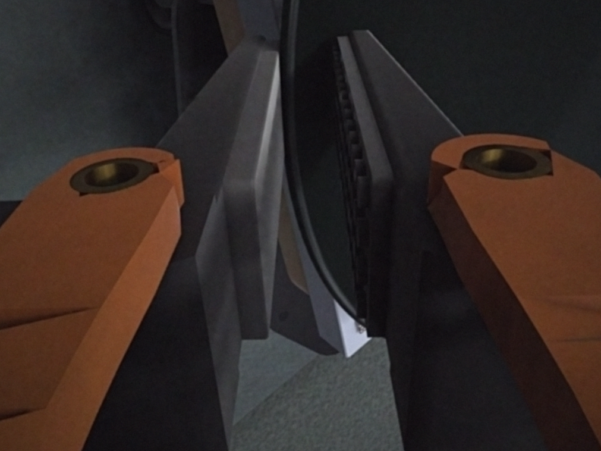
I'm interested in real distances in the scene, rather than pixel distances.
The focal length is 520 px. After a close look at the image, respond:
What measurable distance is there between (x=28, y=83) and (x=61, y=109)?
0.177ft

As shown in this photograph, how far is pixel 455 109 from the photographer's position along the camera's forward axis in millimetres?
157

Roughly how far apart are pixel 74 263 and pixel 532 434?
39 millimetres

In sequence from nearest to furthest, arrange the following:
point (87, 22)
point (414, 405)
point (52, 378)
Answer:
point (52, 378) < point (414, 405) < point (87, 22)

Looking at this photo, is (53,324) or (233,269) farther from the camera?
(233,269)

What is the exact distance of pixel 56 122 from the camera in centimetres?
71.0

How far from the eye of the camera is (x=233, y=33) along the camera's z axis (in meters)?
0.183

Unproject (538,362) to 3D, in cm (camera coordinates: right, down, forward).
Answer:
(1.0, 0.6, 2.3)

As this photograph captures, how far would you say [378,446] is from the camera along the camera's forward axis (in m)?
1.771

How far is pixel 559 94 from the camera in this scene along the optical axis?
193 mm

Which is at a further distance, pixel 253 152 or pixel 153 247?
pixel 253 152

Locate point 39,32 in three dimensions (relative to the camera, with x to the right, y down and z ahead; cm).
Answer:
(-33.5, -24.8, 65.3)

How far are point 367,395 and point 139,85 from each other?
1.176m

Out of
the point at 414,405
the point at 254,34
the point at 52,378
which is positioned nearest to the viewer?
the point at 52,378

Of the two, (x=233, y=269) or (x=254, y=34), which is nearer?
(x=233, y=269)

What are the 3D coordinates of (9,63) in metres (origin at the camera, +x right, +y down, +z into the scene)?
(-0.369, -0.205, 0.645)

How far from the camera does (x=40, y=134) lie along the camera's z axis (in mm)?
702

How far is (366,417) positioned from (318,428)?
22.4 cm

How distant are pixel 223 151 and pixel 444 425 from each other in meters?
0.033

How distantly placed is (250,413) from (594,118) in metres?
1.175

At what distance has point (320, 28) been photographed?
9.9 centimetres

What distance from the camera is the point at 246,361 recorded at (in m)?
1.168

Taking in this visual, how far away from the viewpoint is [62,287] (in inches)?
1.06
